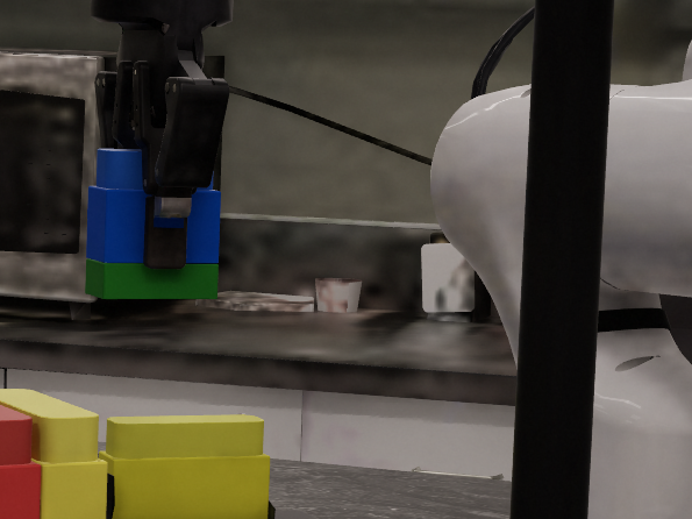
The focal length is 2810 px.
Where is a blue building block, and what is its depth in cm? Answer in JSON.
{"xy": [122, 207], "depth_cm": 145.6}
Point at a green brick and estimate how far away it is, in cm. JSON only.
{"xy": [157, 279], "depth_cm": 146.7}
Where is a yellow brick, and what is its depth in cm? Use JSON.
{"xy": [149, 461], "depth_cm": 161.4}
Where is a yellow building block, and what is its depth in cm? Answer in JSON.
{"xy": [63, 440], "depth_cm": 124.0}
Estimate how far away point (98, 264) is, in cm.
146.5
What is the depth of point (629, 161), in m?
1.446
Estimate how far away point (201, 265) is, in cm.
147.6
